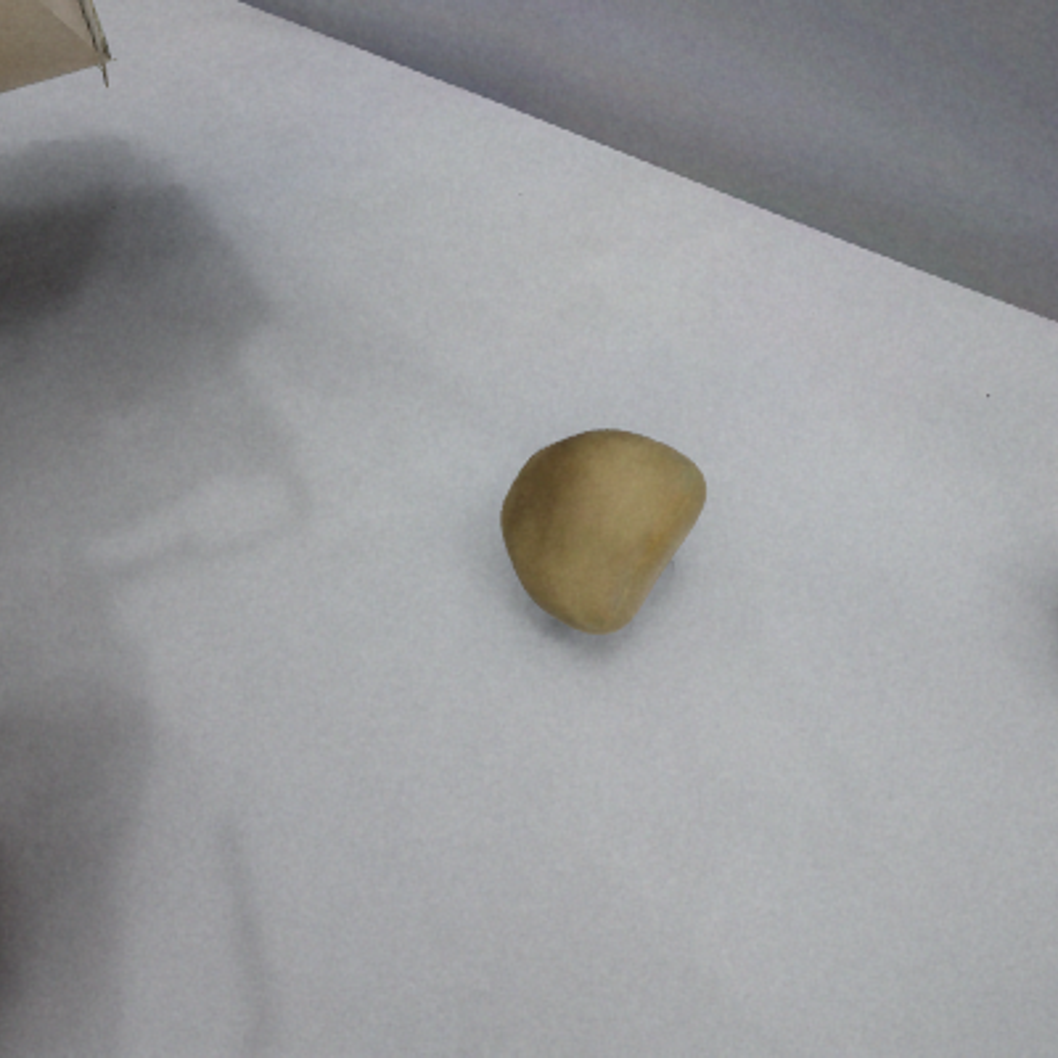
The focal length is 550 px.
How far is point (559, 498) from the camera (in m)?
0.143
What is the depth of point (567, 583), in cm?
14.3
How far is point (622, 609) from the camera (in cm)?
14.6
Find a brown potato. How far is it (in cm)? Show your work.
Pixel: (556, 522)
Edge pixels: (537, 604), (647, 436)
Span in the image = √((647 − 537)² + (604 − 436)²) = 201 px
Real span ≈ 5.6 cm
Depth = focal length × real span / span in the image = 550 × 5.6 / 201 = 15.3 cm
